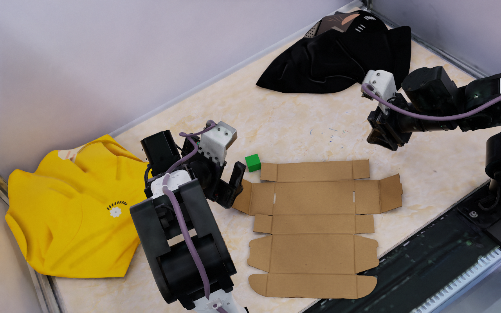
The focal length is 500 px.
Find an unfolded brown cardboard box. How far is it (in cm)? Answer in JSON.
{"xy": [317, 248], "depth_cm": 102.0}
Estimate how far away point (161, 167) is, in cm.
86.3
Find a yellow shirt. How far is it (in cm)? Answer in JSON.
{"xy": [106, 179], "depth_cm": 115.1}
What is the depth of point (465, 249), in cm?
96.4
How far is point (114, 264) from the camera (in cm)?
106.8
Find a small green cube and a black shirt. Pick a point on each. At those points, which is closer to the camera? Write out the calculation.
Small green cube: pixel (254, 165), depth ≈ 117.0 cm
Black shirt: pixel (339, 66), depth ≈ 129.9 cm
Comparison: 117.0 < 129.9
Answer: small green cube
